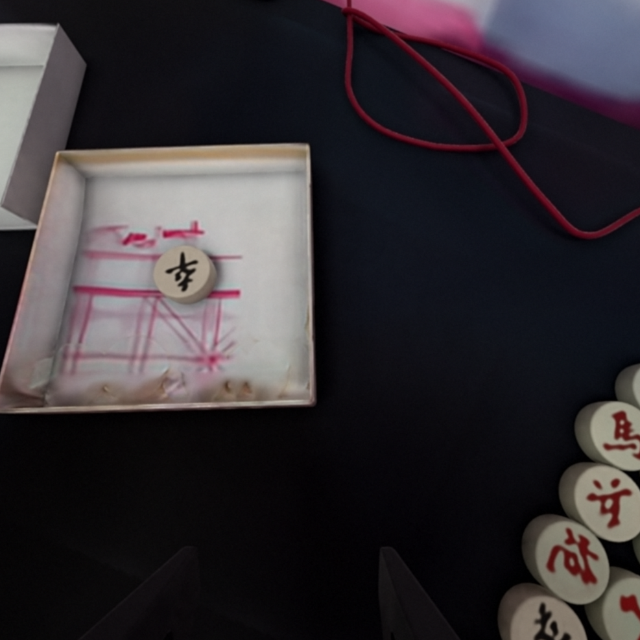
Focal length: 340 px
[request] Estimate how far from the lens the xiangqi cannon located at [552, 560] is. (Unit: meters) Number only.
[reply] 0.125
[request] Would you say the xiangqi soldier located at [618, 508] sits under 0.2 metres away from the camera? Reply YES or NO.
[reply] YES
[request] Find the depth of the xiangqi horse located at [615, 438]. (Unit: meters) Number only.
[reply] 0.136
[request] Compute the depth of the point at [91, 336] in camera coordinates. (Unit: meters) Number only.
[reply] 0.160
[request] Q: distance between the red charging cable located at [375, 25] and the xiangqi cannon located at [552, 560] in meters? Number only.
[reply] 0.271
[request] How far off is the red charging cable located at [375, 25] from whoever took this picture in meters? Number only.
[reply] 0.193
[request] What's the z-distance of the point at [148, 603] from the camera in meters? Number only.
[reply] 0.062
